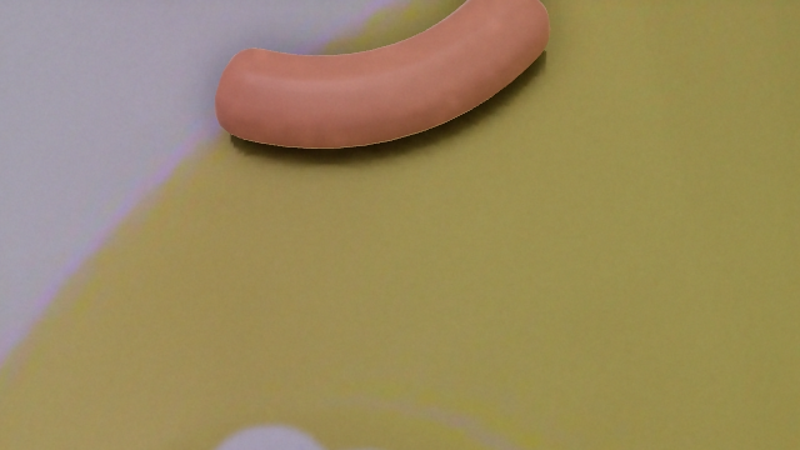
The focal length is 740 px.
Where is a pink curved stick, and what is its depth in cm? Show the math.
Position in the image: (290, 106)
Edges: (216, 117), (547, 44)
Size in pixels = √((547 − 216)² + (117 − 44)²) = 339 px
Real size ≈ 6.8 cm
Depth = focal length × real size / size in pixels = 740 × 6.8 / 339 = 14.8 cm
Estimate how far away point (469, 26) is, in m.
0.145
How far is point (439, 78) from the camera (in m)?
0.143
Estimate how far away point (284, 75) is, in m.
0.141
